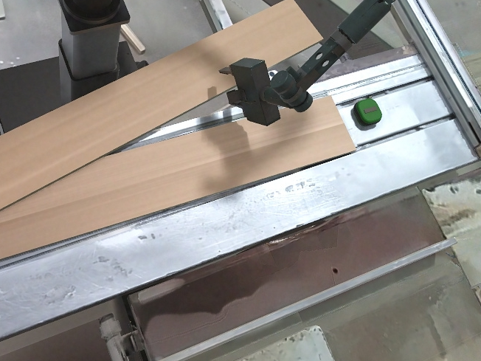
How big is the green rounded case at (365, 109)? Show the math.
Actual size ≈ 7.4 cm
Edge pixels: (361, 100), (373, 124)
Size in the image = √((373 − 361)² + (124 − 100)²) = 27 px
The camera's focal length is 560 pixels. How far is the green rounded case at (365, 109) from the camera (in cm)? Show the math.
Distance = focal length × actual size ÷ size in the image = 560 × 7.4 ÷ 27 = 153.5 cm
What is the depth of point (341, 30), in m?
1.156
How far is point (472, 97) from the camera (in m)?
1.602
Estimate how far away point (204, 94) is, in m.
1.464
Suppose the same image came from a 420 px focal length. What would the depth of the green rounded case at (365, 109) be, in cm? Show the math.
Distance = focal length × actual size ÷ size in the image = 420 × 7.4 ÷ 27 = 115.1 cm
